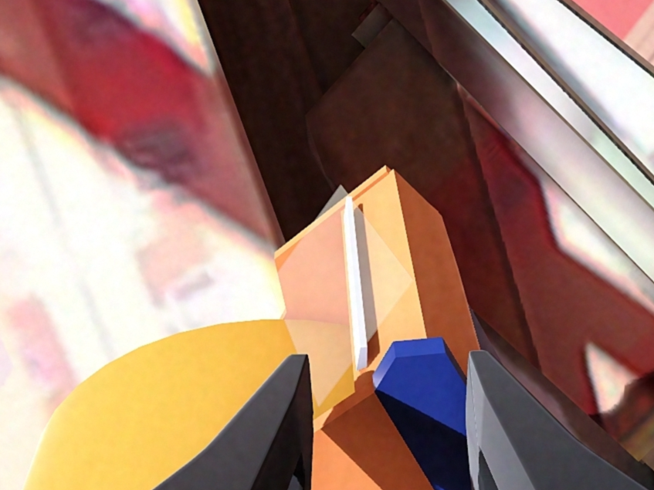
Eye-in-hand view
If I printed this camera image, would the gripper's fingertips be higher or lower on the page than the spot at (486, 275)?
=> In the camera image, the gripper's fingertips appear lower than the spot at (486, 275).
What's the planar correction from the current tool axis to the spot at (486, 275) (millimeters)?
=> Move 55 mm right and 141 mm down.
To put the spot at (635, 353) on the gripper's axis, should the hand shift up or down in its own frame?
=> It's down.
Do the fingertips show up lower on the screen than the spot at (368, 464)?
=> No.
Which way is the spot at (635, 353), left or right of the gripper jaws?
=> Pretty sure it's right.
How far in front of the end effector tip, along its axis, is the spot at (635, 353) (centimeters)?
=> The spot at (635, 353) is 22 cm ahead.
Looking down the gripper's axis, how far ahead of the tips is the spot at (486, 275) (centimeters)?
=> 24 cm ahead.
